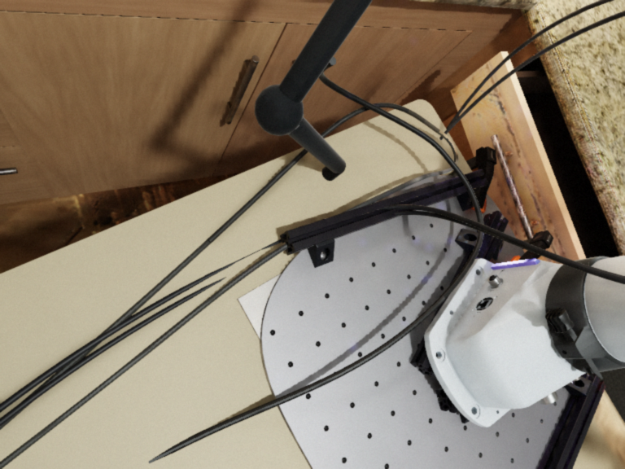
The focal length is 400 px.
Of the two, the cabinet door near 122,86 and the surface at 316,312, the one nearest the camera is the surface at 316,312.
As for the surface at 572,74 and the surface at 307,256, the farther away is the surface at 572,74.
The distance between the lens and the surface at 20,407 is 13 in.
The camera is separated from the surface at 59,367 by 14 in.
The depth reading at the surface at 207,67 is 25 in.
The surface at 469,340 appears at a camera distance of 18 in.
